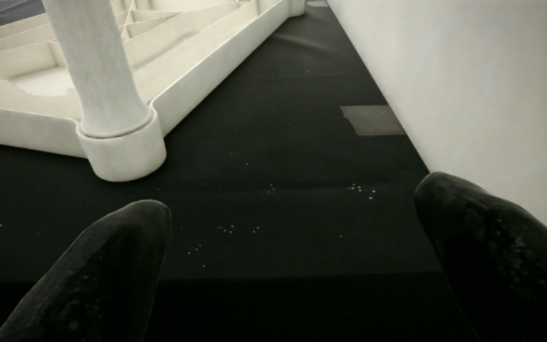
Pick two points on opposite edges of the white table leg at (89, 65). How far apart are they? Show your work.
Actual size ≈ 3.9 cm
Opposite edges: (69, 72), (126, 54)
Size in pixels = √((126 − 69)² + (72 − 54)²) = 60 px
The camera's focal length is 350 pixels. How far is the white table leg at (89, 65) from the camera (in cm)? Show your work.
Depth = focal length × actual size ÷ size in pixels = 350 × 3.9 ÷ 60 = 22.8 cm
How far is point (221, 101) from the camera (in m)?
0.387
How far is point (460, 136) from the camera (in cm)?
24.0
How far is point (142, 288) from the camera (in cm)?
7.5
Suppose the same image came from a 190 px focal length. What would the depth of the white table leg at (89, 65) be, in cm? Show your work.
Depth = focal length × actual size ÷ size in pixels = 190 × 3.9 ÷ 60 = 12.3 cm
